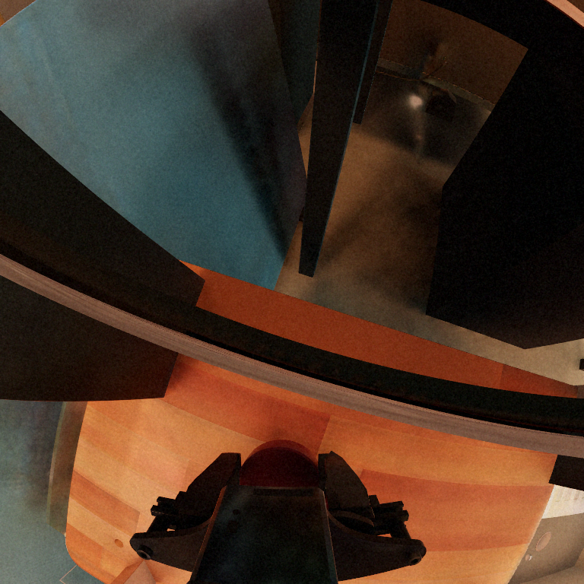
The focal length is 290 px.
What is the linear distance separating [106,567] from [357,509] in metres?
0.235

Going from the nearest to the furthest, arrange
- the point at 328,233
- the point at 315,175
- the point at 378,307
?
the point at 315,175 → the point at 378,307 → the point at 328,233

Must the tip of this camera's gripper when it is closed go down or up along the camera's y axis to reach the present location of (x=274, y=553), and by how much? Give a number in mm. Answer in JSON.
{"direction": "up", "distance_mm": 36}

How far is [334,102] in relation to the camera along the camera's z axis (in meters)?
0.238

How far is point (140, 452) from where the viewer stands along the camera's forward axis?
16.0 cm

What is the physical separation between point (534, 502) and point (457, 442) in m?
0.123

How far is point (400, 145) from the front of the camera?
887 millimetres

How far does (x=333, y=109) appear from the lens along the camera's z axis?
0.247 m

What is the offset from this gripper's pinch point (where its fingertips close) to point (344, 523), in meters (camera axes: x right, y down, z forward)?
(0.023, -0.015, -0.057)

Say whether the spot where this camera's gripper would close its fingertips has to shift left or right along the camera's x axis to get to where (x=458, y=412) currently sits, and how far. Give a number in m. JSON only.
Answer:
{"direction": "right", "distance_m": 0.120}

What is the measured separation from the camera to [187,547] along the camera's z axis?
0.065 m

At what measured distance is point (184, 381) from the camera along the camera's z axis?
0.570 feet

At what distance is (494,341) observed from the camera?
2.344ft

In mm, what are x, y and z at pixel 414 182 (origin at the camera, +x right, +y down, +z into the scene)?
(393, -354, 846)

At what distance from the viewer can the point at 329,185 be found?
14.59 inches

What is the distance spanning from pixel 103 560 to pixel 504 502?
0.326 metres

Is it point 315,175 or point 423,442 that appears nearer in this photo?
point 423,442

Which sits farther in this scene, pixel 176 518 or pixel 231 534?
pixel 176 518

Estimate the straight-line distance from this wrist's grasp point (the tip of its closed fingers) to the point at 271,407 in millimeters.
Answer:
45

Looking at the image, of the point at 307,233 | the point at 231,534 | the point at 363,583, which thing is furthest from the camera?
the point at 307,233

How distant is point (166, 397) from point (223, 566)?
149mm

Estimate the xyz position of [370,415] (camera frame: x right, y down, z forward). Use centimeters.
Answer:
(5.0, 7.8, 16.9)

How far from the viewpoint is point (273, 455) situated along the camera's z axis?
0.405 feet

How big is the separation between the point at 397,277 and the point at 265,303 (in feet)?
2.130

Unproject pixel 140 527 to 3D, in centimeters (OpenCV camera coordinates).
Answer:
(-10.9, 17.0, 14.3)

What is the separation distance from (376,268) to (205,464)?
69.0cm
